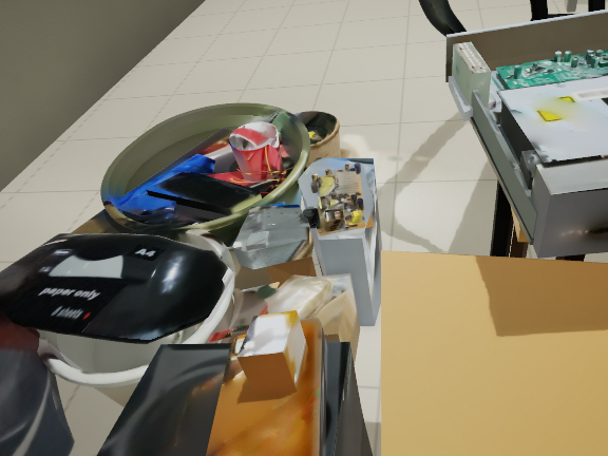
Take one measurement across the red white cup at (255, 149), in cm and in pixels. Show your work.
Real size: about 12.7 cm
Endpoints: (250, 122), (261, 181)
Size in the image = sqrt((261 - 250)^2 + (181 - 122)^2) = 60 px
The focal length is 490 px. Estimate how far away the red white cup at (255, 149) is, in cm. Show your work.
Distance from the camera = focal length * real size / size in the image = 490 * 12.7 / 60 = 103.7 cm
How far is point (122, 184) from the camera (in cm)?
108.3
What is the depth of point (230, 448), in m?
0.366
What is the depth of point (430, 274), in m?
0.509
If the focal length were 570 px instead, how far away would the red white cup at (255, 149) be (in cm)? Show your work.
Distance from the camera = focal length * real size / size in the image = 570 * 12.7 / 60 = 120.7 cm
